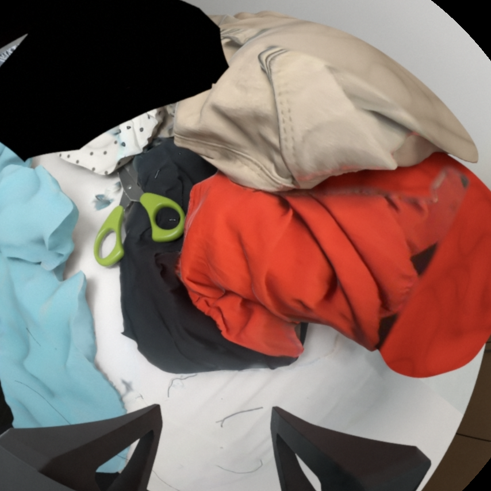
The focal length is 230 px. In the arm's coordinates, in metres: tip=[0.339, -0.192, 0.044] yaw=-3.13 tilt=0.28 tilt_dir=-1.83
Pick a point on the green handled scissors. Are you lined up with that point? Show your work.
Green handled scissors: at (147, 199)
Where the gripper would land: (212, 374)
Offset right in the picture ~ -0.070 m
Offset up in the picture ~ 0.170 m
Picture right, in the arm's axes = (cos(yaw), sin(yaw)) = (cos(-3.13), sin(-3.13)) = (-1.000, -0.012)
Picture up, in the arm's axes = (-sin(yaw), cos(yaw)) = (0.012, -1.000)
Move = offset right * picture right + offset up * picture up = -0.070 * (-1.000, -0.012) + 0.170 * (0.012, -1.000) = (0.072, -0.169) m
Goal = tip + move = (0.339, -0.192) + (0.072, -0.169) = (0.411, -0.361) m
Length of the move = sqrt(0.072**2 + (-0.169)**2) = 0.184 m
Lined up (within 0.02 m)? 0.184 >= 0.02, so no
